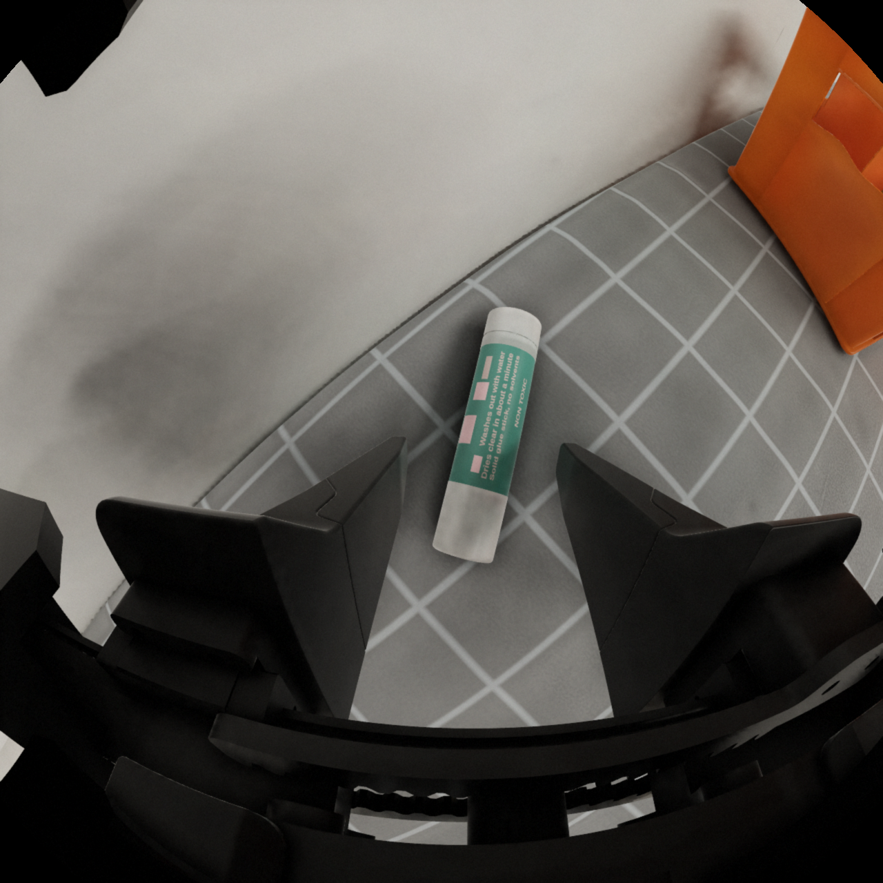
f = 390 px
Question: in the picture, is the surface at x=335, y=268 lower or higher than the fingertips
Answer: Higher

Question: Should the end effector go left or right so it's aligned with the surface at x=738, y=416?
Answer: Right

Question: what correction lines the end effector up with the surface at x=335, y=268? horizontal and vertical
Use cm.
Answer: 4.4 cm to the left; 5.2 cm up

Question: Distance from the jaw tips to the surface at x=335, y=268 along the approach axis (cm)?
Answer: 1.9 cm

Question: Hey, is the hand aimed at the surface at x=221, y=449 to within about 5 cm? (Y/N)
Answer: N

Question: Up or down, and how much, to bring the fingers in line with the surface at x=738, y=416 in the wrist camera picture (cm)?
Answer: 0.7 cm up

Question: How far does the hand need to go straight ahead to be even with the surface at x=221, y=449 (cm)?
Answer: 1.8 cm

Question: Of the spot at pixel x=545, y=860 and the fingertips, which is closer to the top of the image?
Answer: The fingertips

